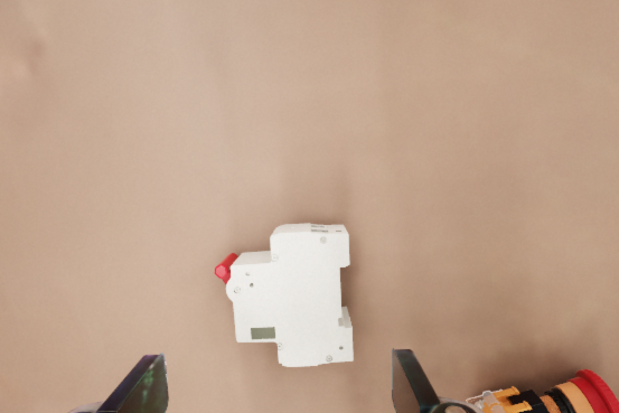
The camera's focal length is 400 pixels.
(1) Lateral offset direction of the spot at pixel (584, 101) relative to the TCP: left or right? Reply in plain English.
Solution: right
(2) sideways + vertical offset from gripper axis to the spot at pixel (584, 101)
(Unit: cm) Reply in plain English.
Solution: To center the spot at pixel (584, 101) on the tool axis, the gripper moves 17.0 cm to the right and 11.7 cm up.
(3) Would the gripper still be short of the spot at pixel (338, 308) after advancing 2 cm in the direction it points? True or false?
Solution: True.
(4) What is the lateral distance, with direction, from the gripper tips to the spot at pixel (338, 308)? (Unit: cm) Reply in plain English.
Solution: 2.6 cm to the right to line up with the spot at pixel (338, 308).
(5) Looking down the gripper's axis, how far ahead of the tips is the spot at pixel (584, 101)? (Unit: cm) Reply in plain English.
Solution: Approx. 9.3 cm.
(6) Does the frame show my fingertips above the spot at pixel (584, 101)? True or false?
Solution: False.
